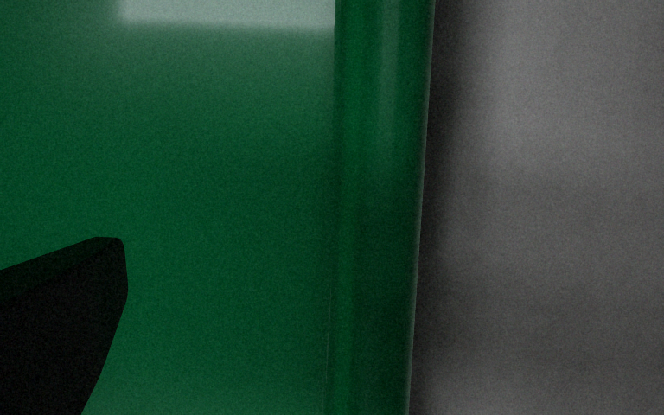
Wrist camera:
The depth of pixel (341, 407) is 16 centimetres.
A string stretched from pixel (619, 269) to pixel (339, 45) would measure 8 centimetres.
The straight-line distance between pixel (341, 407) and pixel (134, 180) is 8 centimetres.
